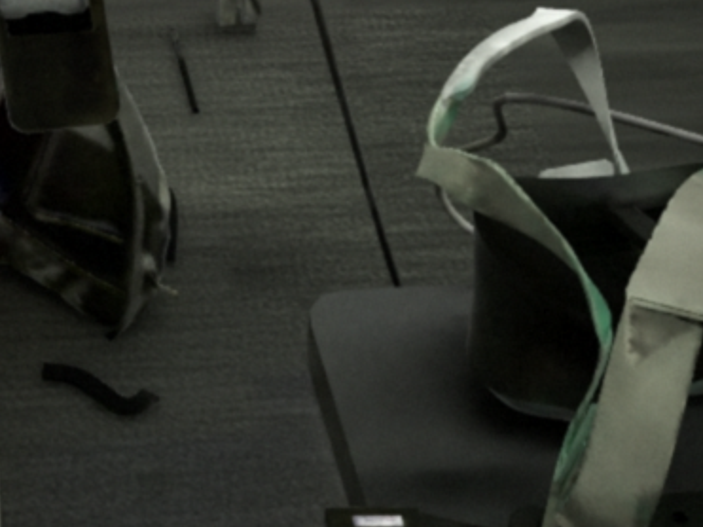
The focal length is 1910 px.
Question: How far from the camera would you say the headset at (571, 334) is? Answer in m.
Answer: 0.71 metres

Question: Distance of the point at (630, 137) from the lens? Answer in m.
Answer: 2.26 metres

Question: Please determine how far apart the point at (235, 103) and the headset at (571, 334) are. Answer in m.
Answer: 1.57 metres

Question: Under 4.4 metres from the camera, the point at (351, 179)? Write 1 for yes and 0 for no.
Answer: 1

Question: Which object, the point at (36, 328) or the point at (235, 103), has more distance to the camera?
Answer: the point at (235, 103)

